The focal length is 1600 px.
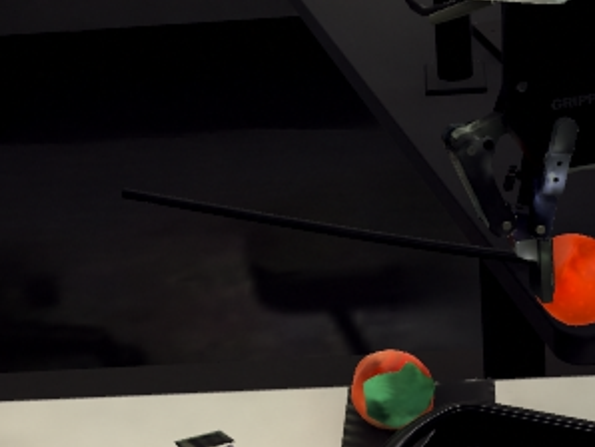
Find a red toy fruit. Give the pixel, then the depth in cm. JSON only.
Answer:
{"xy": [584, 290], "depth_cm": 83.4}

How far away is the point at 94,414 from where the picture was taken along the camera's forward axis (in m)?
1.095

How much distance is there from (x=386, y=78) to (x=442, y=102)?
0.090 metres

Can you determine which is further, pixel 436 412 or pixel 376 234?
pixel 376 234

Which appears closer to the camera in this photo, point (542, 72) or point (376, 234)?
point (542, 72)

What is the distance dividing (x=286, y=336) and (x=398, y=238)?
1.491 meters

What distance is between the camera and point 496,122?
0.803m

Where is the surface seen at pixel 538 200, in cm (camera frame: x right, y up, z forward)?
(12.3, 1.2, 81.4)

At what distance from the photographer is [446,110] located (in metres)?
1.500

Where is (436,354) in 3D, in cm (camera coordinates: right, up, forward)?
(22.8, -21.5, 262.3)

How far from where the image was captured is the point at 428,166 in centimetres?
139.4

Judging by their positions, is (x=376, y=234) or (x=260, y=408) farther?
(x=376, y=234)

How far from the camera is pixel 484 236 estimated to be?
1260 mm

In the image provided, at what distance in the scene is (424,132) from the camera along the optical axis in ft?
4.782

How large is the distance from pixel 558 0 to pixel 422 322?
204.1 cm

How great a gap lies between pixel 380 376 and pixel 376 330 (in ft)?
5.566

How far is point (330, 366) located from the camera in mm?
2621

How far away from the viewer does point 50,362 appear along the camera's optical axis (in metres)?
2.722
